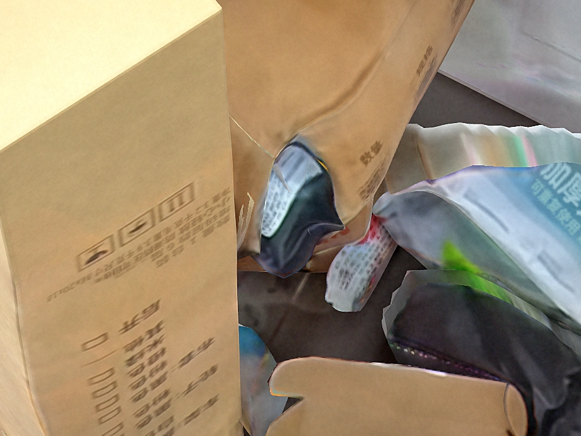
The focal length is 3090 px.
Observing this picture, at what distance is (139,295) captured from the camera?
2319 mm

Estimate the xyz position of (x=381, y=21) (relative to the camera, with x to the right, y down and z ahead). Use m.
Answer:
(0.074, -0.159, 2.506)

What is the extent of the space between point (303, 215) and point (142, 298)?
25.1 centimetres

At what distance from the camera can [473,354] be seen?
2686 mm

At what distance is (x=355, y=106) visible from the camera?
2.487 meters

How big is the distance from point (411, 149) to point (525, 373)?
235mm

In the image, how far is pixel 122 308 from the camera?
2.319 meters

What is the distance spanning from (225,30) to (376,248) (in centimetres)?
39.8

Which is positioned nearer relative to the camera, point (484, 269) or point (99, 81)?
point (99, 81)

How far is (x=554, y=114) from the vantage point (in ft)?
9.537

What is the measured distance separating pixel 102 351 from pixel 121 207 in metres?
0.223

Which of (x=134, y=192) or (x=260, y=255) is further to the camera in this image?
(x=260, y=255)

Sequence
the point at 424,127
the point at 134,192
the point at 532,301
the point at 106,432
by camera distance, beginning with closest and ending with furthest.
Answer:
1. the point at 134,192
2. the point at 106,432
3. the point at 532,301
4. the point at 424,127

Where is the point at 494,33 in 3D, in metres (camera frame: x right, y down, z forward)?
(0.188, -0.169, 2.835)

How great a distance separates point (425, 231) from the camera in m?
2.803

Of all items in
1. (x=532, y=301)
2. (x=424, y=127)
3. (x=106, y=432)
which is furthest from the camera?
(x=424, y=127)

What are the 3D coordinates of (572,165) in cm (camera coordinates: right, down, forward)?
(24.6, -4.6, 269.9)

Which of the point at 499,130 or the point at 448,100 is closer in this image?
the point at 499,130

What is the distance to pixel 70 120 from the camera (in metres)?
2.008

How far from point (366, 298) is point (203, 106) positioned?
726mm

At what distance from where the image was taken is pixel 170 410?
8.444ft

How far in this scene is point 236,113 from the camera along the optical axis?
247.9 cm

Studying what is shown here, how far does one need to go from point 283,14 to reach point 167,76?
0.474 m
